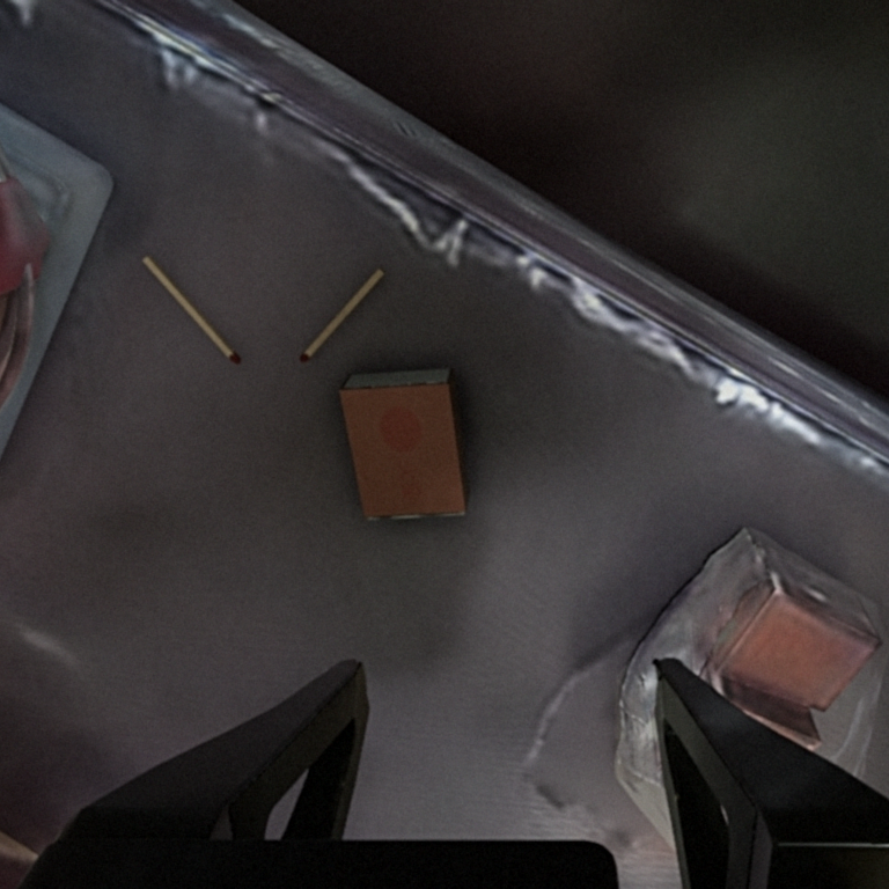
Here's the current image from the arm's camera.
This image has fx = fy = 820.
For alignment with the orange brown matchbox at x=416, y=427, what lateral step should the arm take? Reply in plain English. 3.4 cm to the left, approximately.
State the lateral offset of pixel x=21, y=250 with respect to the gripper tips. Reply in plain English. Roughly 12.2 cm to the left.
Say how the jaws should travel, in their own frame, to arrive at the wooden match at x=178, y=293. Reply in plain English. Shift 10.8 cm to the left, 6.2 cm up and 11.4 cm forward.
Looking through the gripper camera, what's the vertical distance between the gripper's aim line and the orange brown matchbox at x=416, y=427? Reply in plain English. The orange brown matchbox at x=416, y=427 is 2.0 cm up.
